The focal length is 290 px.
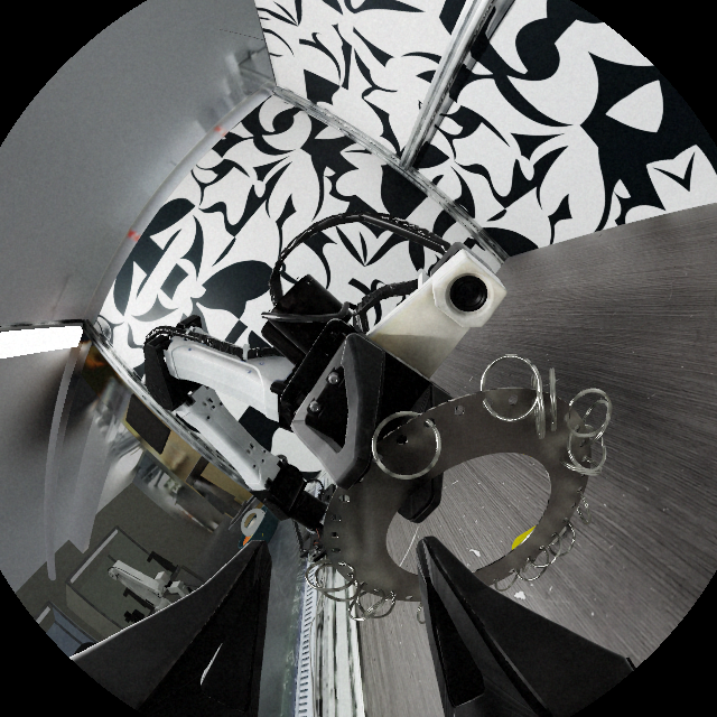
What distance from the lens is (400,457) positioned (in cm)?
10.0

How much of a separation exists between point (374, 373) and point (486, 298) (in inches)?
2.79

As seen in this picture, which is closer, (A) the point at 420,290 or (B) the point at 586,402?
(A) the point at 420,290

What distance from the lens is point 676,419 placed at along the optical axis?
12.2 centimetres

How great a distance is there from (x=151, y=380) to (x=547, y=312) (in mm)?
614

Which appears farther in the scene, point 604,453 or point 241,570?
point 604,453

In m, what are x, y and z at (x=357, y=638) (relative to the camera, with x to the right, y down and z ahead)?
(-0.001, 0.332, 0.225)

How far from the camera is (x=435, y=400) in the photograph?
14.6cm

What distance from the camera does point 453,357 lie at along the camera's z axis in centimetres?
60.5

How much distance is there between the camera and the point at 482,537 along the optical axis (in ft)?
0.760

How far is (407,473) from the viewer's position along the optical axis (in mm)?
102

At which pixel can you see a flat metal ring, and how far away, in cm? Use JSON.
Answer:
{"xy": [524, 430], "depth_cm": 10.0}

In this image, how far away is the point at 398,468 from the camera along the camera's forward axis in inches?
3.98

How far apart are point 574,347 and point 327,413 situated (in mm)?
324

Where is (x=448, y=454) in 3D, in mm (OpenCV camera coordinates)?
(34, 36, 100)

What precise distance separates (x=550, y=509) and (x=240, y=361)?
312mm

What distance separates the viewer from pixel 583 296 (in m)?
0.325

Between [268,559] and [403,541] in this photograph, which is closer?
[268,559]
